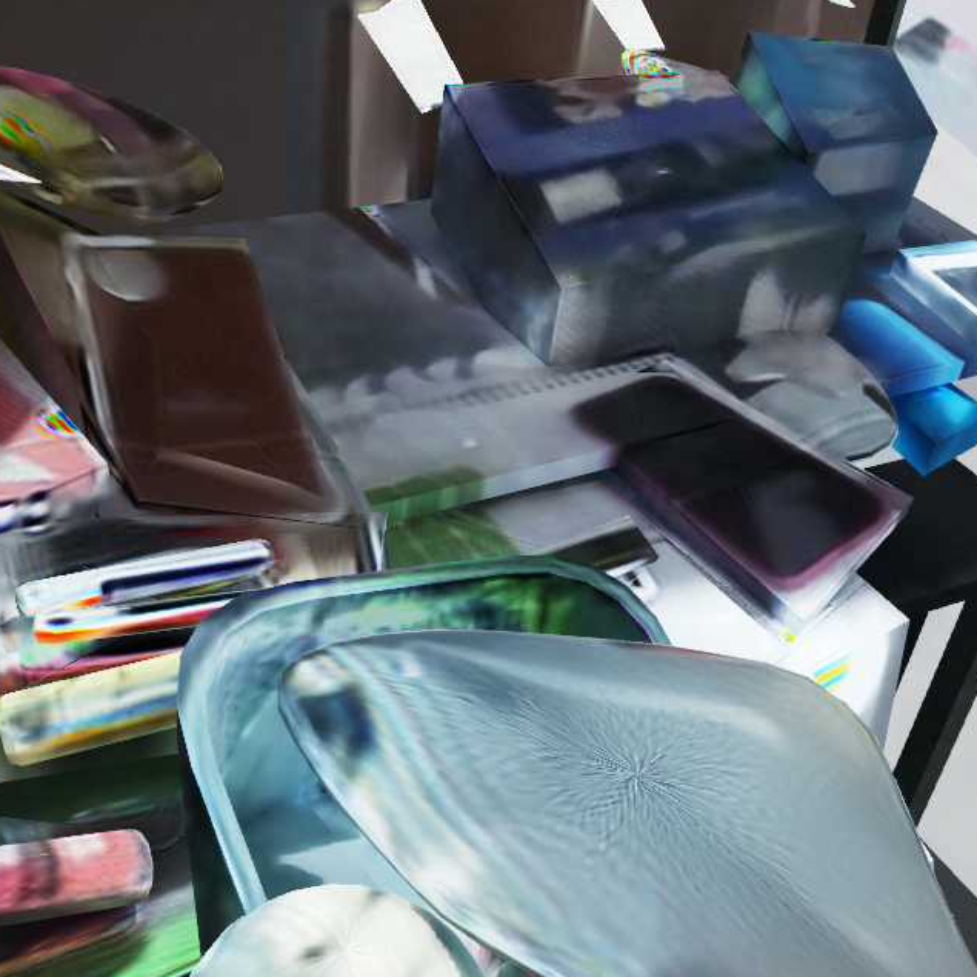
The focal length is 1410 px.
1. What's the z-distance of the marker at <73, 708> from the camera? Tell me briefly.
I'd say 16.1 inches.
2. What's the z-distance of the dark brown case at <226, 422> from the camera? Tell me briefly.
I'd say 20.4 inches.
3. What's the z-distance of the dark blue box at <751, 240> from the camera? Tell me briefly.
I'd say 29.3 inches.
